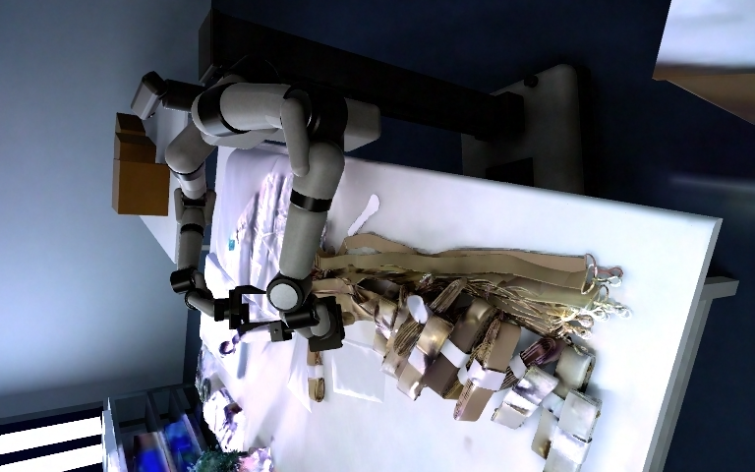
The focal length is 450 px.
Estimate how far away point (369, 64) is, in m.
1.180
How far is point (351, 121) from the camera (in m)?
1.092
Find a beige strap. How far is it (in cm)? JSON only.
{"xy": [502, 263], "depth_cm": 83.6}
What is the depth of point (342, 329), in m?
0.886
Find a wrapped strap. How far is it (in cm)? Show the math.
Pixel: (472, 329)
Edges: (432, 390), (487, 300)
Size in pixels = sqrt((487 - 432)^2 + (390 - 300)^2) = 105 px
True size ≈ 19.7 cm
Depth = focal length * true size / size in pixels = 450 * 19.7 / 105 = 84.4 cm
